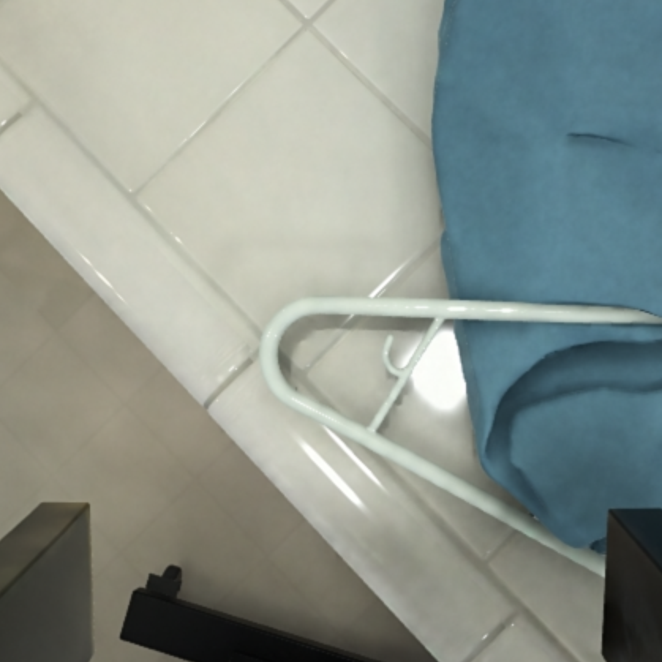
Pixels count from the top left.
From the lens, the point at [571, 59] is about 318 millimetres away.
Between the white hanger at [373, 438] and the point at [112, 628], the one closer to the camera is the white hanger at [373, 438].
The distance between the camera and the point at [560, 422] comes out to 333 millimetres.
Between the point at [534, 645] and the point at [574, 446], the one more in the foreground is the point at [574, 446].
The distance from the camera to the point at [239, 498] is 1318 millimetres.
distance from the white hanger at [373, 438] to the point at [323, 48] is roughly 178 millimetres
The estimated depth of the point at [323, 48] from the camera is 409 millimetres.
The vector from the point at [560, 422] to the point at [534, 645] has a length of 108 millimetres.
